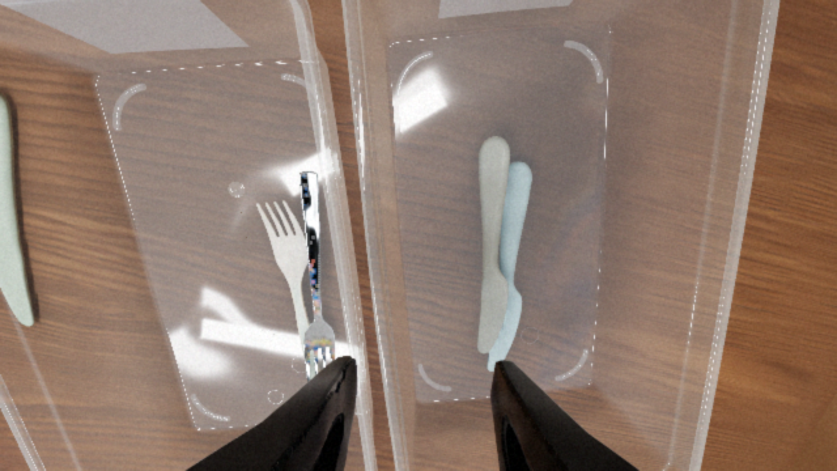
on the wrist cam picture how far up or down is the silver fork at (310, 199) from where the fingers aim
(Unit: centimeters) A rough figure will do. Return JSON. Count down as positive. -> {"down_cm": -1}
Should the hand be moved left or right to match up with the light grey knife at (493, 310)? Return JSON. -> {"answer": "right"}
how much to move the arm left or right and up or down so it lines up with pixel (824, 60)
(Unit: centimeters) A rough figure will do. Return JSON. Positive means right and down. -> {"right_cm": 29, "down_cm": -11}
